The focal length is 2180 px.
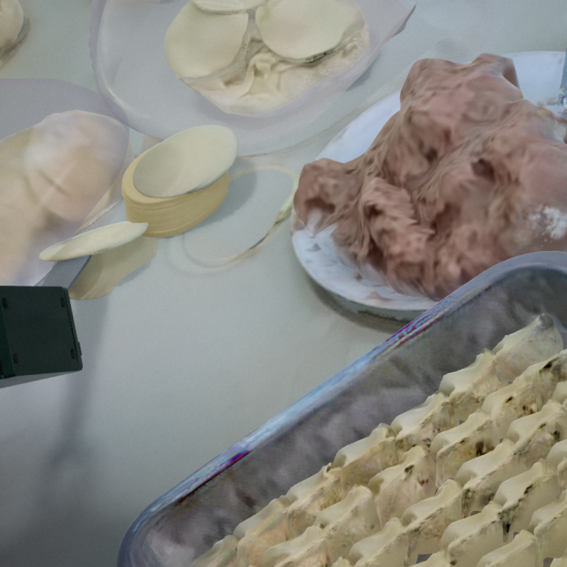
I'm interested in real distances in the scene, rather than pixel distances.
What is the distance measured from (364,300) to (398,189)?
0.227 ft

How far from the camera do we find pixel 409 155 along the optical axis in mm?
1248

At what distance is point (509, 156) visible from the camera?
3.906 feet

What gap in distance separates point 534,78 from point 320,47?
15.3cm

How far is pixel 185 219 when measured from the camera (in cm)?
136.9

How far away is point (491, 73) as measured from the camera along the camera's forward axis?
1.260 m

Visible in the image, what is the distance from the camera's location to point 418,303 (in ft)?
3.980

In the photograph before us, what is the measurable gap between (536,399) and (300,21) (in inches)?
15.85

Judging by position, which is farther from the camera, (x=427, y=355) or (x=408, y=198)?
(x=408, y=198)

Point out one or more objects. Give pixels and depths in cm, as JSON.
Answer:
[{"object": "pale dough disc", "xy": [100, 245], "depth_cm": 135.2}, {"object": "white plate", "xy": [350, 284], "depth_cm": 125.0}]

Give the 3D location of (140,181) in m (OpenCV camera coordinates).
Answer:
(-0.090, -0.064, 1.381)

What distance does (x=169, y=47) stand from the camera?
1455 millimetres

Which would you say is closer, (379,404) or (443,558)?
(443,558)

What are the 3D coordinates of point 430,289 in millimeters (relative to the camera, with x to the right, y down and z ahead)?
(81, 3, 1206)

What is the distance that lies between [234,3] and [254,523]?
45.5cm

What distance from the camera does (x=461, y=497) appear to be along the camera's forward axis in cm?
108.4

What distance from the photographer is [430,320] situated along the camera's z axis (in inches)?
45.21

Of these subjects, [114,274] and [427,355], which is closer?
[427,355]
